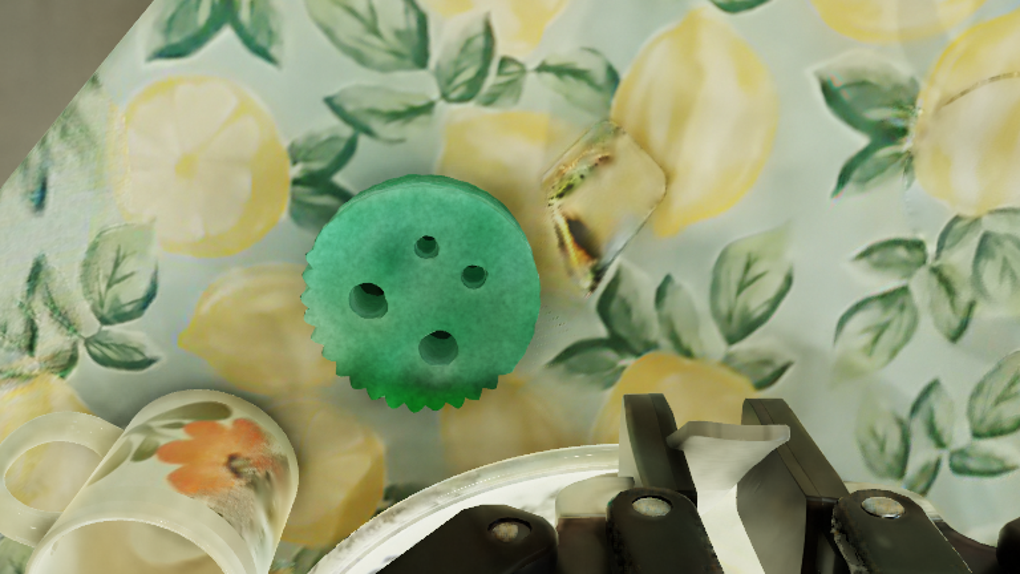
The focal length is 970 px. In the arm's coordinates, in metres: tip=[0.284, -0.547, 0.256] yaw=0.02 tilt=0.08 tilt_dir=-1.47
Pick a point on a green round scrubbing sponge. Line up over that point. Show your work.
Green round scrubbing sponge: pixel (500, 304)
Spot straight below the gripper: (590, 145)
Error right in the image ≈ -0.036 m
Error up in the image ≈ -0.055 m
Image right, in the arm's axes = (cos(yaw), sin(yaw)) = (cos(0.02), sin(0.02)) = (1.000, 0.020)
Image up, in the arm's axes = (-sin(yaw), cos(yaw)) = (-0.020, 1.000)
Move = error right × image right + error up × image up = -0.036 × (1.000, 0.020) + (-0.055) × (-0.020, 1.000) = (-0.035, -0.056) m
New position = tip + move = (0.284, -0.547) + (-0.035, -0.056) = (0.249, -0.603) m
Distance to move = √((-0.035)² + (-0.056)²) = 0.066 m
Lined up already (within 0.02 m)? 0.066 ≥ 0.02, so no
